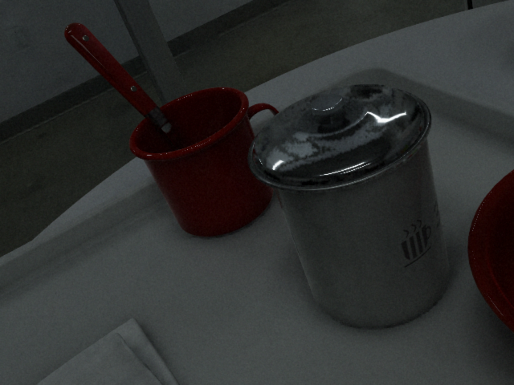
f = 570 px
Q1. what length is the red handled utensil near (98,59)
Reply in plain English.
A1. The actual length of the red handled utensil near (98,59) is close to 0.111 m.

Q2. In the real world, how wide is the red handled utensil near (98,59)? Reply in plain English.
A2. Width-wise, the red handled utensil near (98,59) comes in at 0.015 m.

